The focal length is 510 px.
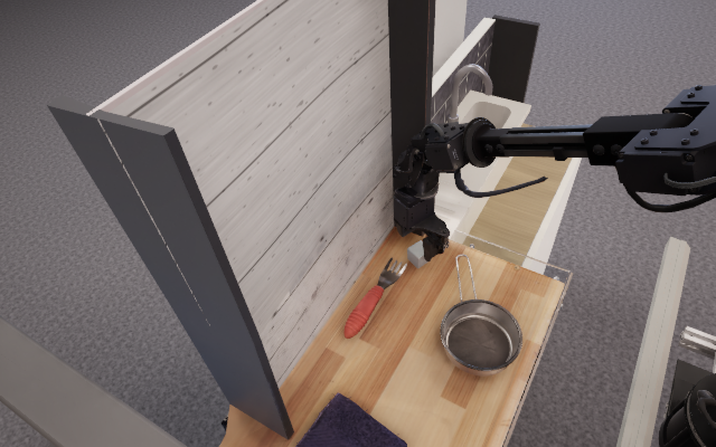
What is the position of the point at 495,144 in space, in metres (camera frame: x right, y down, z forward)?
(0.128, -0.073, 0.470)

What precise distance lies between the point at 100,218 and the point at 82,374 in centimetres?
147.6

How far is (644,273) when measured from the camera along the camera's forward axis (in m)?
1.383

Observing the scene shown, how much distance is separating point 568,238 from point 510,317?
98.0 cm

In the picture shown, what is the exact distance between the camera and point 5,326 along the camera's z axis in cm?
39.9

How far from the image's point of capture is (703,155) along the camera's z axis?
0.306 m

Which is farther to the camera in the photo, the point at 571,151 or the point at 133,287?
the point at 133,287

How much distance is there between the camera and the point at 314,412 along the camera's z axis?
0.574 meters

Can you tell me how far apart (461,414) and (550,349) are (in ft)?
2.579

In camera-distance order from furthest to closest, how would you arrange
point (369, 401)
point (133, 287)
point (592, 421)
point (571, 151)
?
point (133, 287) → point (592, 421) → point (369, 401) → point (571, 151)

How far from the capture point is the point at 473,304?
62.9cm

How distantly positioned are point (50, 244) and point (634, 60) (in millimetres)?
2305

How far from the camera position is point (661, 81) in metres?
1.983

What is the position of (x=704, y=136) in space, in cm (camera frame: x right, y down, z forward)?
(20.9, -5.2, 30.5)

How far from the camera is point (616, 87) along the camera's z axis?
1974 mm

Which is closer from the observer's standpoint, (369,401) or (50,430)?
(50,430)

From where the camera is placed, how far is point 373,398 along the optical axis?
1.905ft
